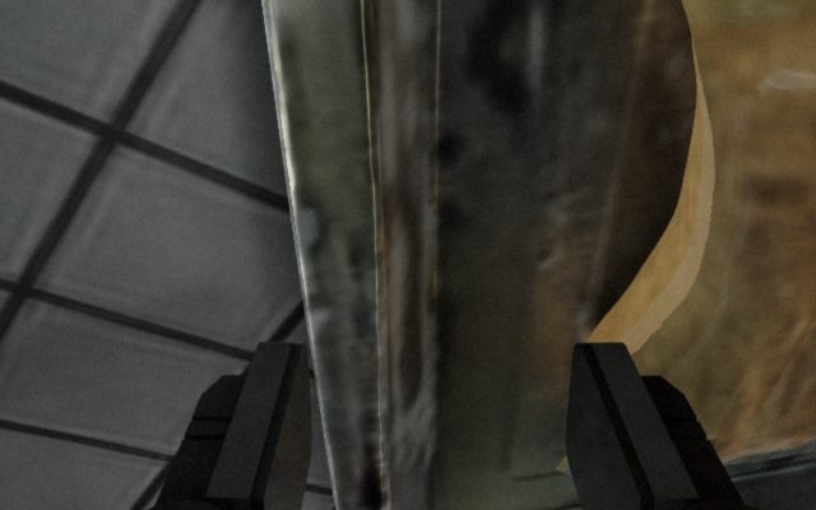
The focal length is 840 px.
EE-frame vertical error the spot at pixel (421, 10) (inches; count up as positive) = 2.2
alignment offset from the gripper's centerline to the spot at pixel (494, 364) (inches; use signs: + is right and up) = 0.5, -0.9
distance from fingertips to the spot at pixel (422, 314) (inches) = 1.4
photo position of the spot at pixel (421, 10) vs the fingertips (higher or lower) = higher
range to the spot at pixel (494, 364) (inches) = 7.1
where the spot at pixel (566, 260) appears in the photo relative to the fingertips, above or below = above
